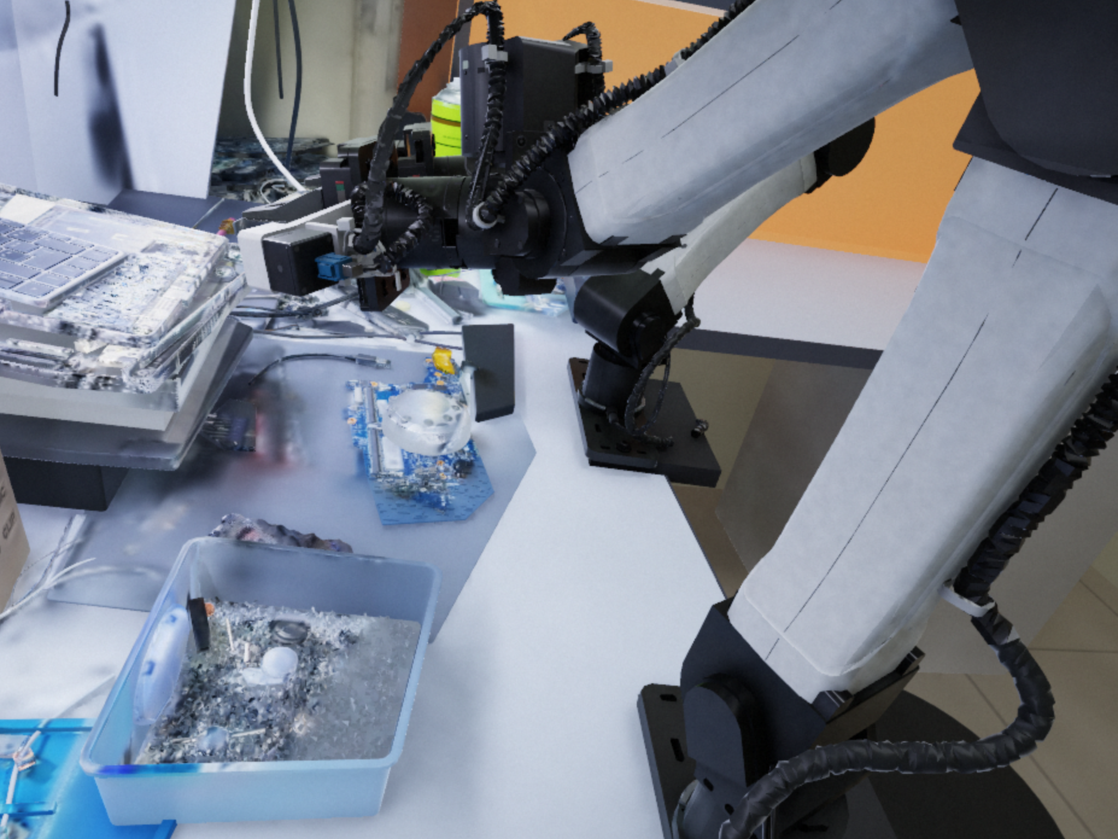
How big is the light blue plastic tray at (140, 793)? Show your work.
True size ≈ 14.6 cm
Opposite edges: (118, 675), (410, 710)
Apparent size = √((410 - 118)² + (710 - 675)²) = 294 px
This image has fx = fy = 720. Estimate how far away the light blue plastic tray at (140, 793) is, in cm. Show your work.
Depth = focal length · true size / apparent size = 720 · 14.6 / 294 = 35.8 cm
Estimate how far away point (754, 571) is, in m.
0.301
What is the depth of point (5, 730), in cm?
37.7
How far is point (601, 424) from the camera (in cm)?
71.9
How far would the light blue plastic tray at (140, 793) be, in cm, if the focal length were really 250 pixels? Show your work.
Depth = focal length · true size / apparent size = 250 · 14.6 / 294 = 12.4 cm
